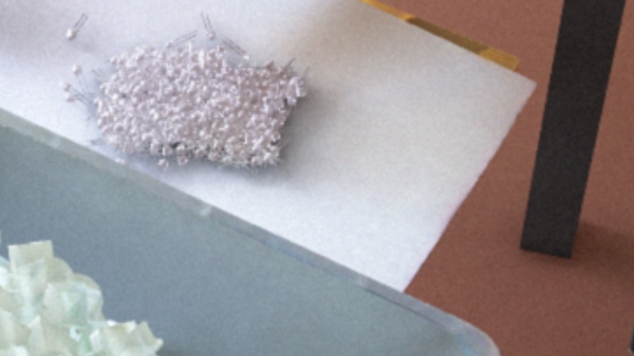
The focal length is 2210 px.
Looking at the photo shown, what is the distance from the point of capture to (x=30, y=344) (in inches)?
40.38

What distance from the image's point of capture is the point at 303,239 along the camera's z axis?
3.896ft

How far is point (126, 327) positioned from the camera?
3.384 feet

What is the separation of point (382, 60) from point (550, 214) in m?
0.500

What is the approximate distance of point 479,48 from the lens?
127.5 centimetres

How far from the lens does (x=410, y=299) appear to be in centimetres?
100.0

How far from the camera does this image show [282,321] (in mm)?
1057

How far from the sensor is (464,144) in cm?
123.0

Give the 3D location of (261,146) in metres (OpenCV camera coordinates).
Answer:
(-0.030, -0.017, 1.214)

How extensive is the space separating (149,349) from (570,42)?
0.630 m

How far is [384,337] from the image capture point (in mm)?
1023

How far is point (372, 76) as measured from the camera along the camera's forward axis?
1.259 m

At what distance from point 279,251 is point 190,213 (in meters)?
0.047

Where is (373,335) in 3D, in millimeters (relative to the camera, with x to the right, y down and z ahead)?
(26, 73, 1027)

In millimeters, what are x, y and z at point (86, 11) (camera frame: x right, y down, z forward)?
(-134, -97, 1282)
